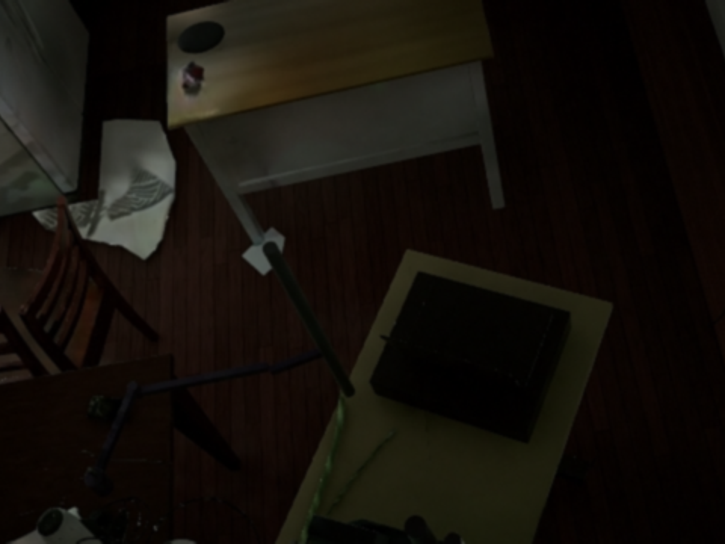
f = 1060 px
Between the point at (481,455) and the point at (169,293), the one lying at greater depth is the point at (169,293).
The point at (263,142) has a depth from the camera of 3.62 m.
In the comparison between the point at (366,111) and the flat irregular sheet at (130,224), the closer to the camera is the point at (366,111).
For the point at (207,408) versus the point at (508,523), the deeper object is the point at (207,408).
